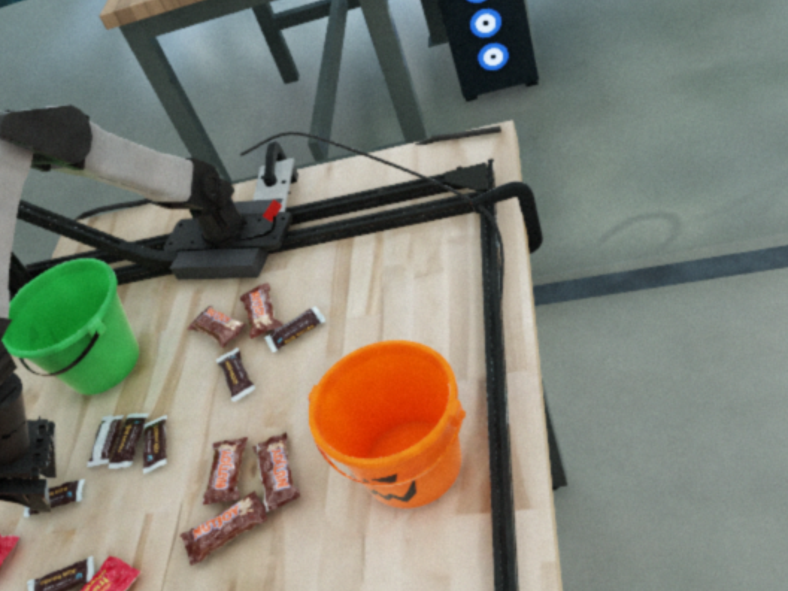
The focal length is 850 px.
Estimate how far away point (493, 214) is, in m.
1.104
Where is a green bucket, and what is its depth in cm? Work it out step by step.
Position in the image: (76, 329)
Endpoints: (46, 270), (87, 395)
Apparent size = √((87 − 46)² + (395 − 270)²) = 132 px
Physical size ≈ 18.2 cm
Depth = focal length × physical size / apparent size = 850 × 18.2 / 132 = 117.2 cm
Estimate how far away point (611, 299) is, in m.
2.099
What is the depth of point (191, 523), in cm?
96.3
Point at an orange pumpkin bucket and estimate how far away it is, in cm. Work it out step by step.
Position in the image: (405, 426)
Endpoints: (366, 344), (412, 507)
Apparent size = √((412 − 366)² + (507 − 344)²) = 169 px
Physical size ≈ 17.2 cm
Depth = focal length × physical size / apparent size = 850 × 17.2 / 169 = 86.5 cm
